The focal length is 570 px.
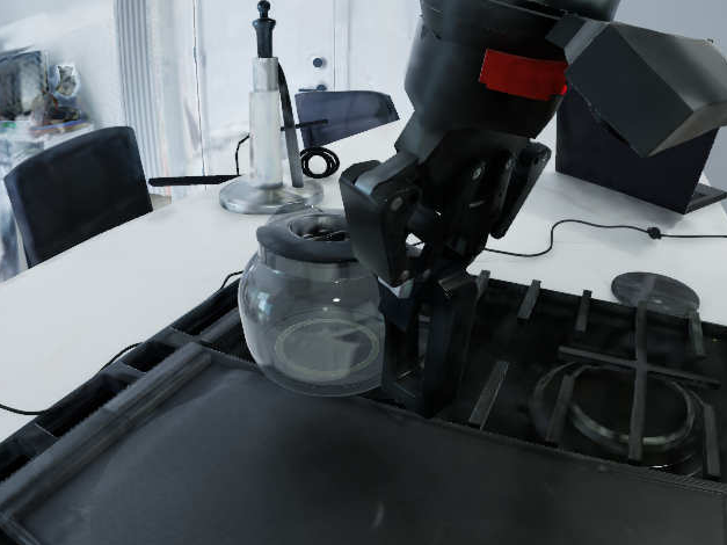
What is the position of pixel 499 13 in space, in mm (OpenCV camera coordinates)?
(49, -95, 188)

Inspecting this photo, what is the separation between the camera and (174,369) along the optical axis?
43.8cm

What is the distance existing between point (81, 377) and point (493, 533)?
0.382m

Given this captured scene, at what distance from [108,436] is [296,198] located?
57.1cm

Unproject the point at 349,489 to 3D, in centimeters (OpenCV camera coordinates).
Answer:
(-0.9, 13.4, 33.2)

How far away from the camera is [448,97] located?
0.707 feet

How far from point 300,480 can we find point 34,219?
875 millimetres

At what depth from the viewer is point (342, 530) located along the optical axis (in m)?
0.302

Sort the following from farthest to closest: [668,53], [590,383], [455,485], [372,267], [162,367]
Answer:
1. [590,383]
2. [162,367]
3. [455,485]
4. [372,267]
5. [668,53]

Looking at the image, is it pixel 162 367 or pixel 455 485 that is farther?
pixel 162 367

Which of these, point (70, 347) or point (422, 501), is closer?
point (422, 501)

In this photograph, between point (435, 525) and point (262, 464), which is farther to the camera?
point (262, 464)

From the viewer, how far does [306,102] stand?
2.079m

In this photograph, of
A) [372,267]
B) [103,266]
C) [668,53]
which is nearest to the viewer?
[668,53]

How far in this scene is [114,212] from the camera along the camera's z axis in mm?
1219

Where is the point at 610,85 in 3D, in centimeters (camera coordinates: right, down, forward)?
(7.0, -5.3, 14.4)

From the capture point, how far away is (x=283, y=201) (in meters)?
0.870

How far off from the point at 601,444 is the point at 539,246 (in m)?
0.380

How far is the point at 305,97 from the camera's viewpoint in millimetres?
2072

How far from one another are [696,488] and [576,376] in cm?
18.0

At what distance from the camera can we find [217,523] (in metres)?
0.303

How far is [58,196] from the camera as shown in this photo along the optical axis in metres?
1.034

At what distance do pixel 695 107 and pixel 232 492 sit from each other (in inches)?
12.49
